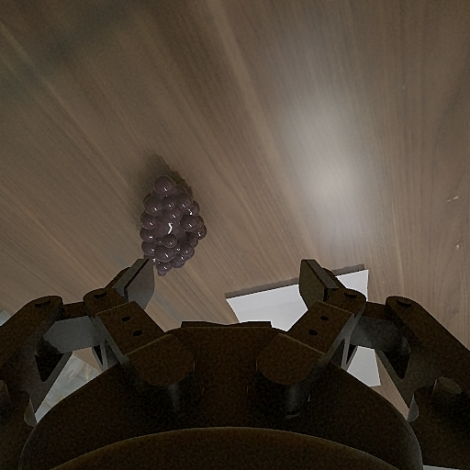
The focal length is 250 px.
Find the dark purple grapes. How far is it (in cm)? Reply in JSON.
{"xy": [161, 241], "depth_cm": 28.4}
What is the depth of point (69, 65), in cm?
23.5
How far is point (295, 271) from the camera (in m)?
0.383
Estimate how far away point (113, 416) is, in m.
0.055
